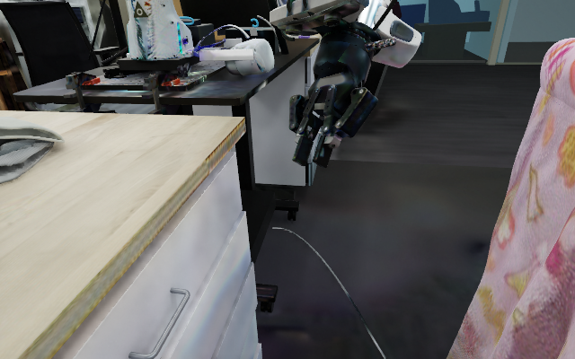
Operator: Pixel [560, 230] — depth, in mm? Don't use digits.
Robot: four hundred eighteen millimetres
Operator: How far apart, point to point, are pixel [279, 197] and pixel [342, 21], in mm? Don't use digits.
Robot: one thousand seven hundred sixty-seven millimetres
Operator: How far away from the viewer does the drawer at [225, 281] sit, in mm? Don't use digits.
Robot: six hundred eighty-five millimetres
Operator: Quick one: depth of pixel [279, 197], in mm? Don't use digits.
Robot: two thousand one hundred seventy-nine millimetres
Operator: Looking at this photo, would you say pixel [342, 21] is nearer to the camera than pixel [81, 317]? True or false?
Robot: false
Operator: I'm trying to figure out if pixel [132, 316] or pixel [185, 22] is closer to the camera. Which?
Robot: pixel [132, 316]
